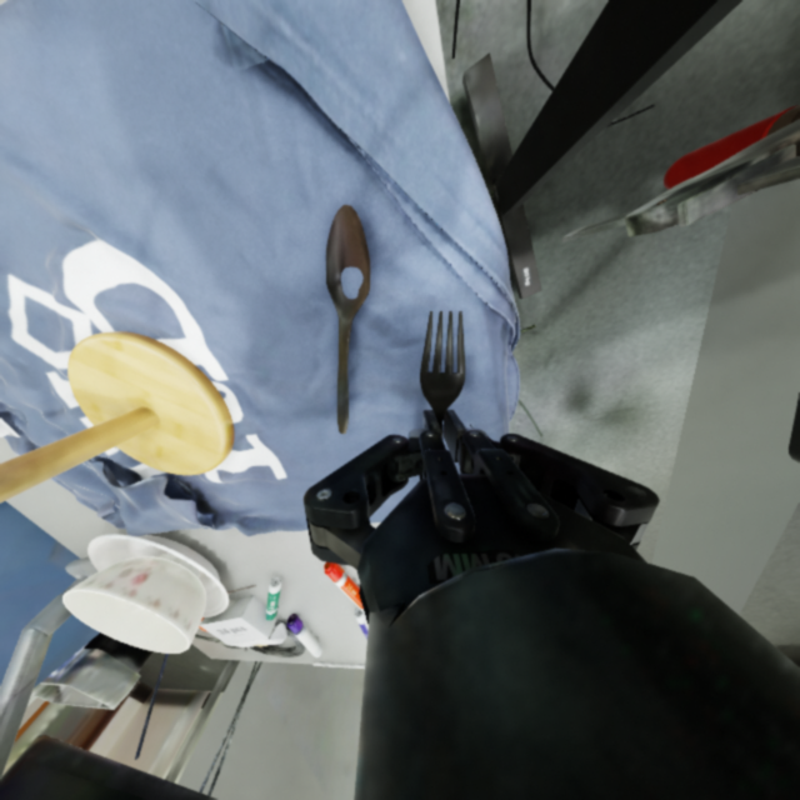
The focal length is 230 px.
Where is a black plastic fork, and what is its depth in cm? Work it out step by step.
Position in the image: (445, 384)
Endpoints: (420, 374), (464, 374)
Size in pixels = 464 - 420 = 44 px
Real size ~ 2.8 cm
Distance from the camera = focal length * real size / size in pixels = 230 * 2.8 / 44 = 14.6 cm
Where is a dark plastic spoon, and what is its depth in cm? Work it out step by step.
Position in the image: (348, 248)
Endpoints: (348, 205), (348, 423)
Size in pixels = 423 - 205 = 218 px
Real size ~ 16.6 cm
Distance from the camera = focal length * real size / size in pixels = 230 * 16.6 / 218 = 17.5 cm
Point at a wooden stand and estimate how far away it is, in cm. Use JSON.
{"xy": [174, 403], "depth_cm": 22.7}
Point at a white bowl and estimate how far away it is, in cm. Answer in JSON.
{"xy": [164, 583], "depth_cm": 32.2}
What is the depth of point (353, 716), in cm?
80.5
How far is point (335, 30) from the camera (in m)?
0.112
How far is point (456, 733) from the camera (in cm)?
2.7
